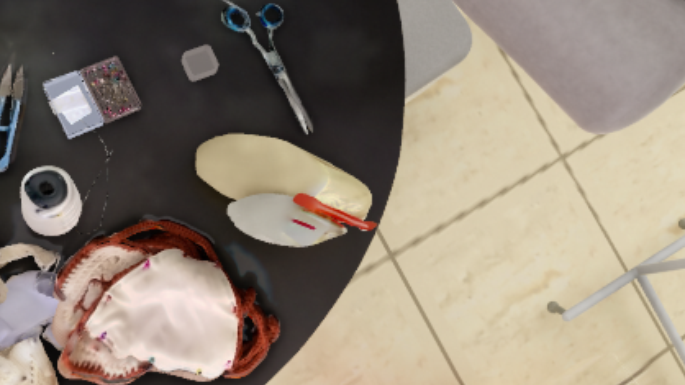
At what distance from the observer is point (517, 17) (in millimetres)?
441

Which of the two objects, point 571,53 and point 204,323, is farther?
point 204,323

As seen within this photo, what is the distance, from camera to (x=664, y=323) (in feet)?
5.75

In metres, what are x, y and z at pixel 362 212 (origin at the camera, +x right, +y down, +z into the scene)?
(0.019, 0.018, 0.748)

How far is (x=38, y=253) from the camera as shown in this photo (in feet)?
2.29

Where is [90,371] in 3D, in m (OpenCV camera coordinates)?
(-0.218, 0.155, 0.685)

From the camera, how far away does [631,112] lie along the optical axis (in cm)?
43.6

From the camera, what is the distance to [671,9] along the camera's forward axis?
0.43 meters

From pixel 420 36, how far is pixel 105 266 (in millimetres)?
914

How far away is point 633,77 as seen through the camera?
425 millimetres

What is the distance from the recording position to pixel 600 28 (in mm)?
425

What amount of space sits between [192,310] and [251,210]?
10.6 cm

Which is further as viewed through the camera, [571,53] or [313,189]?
[313,189]

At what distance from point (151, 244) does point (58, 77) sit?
18.1 cm

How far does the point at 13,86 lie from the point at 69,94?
5.0 cm

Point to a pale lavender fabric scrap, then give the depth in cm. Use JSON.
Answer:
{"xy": [27, 315], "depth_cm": 68.5}

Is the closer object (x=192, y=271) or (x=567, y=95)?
(x=567, y=95)

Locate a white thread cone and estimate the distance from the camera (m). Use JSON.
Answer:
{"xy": [61, 208], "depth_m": 0.628}

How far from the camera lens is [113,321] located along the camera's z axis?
69.0 centimetres
